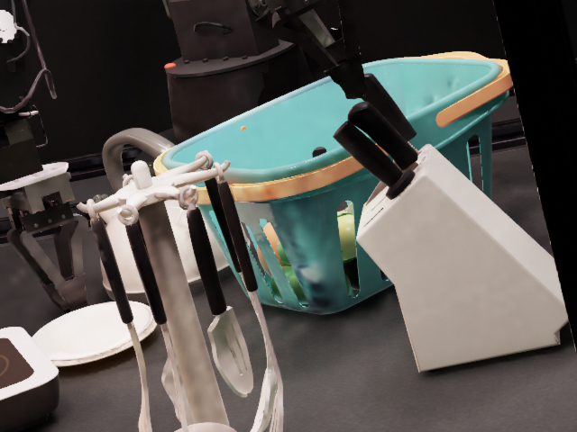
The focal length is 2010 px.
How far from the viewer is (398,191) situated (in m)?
1.272

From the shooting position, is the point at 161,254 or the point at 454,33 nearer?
the point at 161,254

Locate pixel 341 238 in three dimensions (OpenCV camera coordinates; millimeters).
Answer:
(38, 17, 1448)

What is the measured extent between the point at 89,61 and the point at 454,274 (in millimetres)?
816

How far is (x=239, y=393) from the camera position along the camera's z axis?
113.0 centimetres

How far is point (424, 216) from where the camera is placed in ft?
4.187

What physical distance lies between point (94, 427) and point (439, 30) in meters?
0.704

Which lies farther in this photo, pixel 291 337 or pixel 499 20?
pixel 291 337

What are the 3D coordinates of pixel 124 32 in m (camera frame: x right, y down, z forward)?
(-0.163, -0.183, 2.005)

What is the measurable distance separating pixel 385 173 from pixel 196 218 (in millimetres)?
208

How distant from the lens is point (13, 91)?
5.114 feet

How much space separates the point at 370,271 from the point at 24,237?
0.280m

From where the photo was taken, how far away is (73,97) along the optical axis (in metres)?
2.032

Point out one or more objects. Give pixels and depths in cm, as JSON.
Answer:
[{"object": "black handled utensil", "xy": [196, 228], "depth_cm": 110.2}, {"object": "black handled knife", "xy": [371, 117], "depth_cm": 127.7}, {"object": "kitchen utensil", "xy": [123, 300], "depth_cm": 113.6}, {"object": "hanging utensil", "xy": [232, 213], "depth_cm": 113.6}, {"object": "knife block", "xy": [441, 249], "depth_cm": 128.1}, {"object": "utensil stand", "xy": [197, 391], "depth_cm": 115.8}]

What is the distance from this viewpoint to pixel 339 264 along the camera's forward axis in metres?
1.440

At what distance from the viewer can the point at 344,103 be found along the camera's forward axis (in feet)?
5.293

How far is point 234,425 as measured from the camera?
51.83 inches

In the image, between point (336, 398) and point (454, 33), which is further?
point (454, 33)
